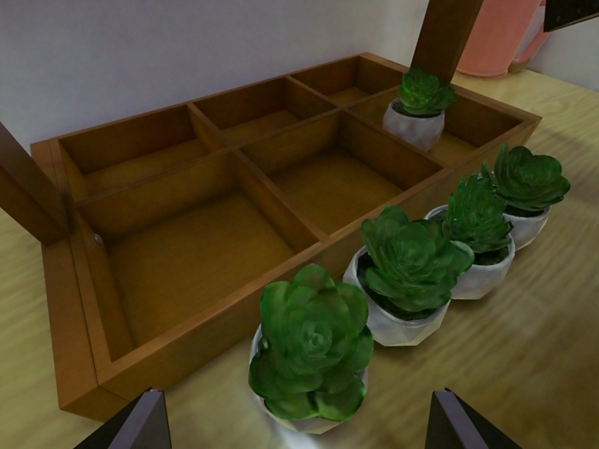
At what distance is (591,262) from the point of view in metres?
0.227

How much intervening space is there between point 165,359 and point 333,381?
87mm

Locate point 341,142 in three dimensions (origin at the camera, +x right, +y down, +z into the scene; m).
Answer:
(0.048, -0.095, 0.325)

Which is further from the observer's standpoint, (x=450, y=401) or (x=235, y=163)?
(x=235, y=163)

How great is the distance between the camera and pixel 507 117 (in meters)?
0.292

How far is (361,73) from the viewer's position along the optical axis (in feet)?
1.392

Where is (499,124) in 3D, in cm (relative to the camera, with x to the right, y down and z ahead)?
(21.5, -10.8, 30.1)

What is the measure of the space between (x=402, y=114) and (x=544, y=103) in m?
0.294

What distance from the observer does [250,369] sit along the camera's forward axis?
0.115 meters

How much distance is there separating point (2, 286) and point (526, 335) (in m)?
0.380

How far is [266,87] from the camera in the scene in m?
0.358

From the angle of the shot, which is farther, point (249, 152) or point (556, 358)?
point (249, 152)

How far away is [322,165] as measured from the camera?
0.307 metres

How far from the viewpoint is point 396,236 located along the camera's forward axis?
0.510ft

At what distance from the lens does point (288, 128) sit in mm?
277

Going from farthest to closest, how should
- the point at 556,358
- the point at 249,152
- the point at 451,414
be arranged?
the point at 249,152 → the point at 556,358 → the point at 451,414

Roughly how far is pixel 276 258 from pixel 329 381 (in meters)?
0.115
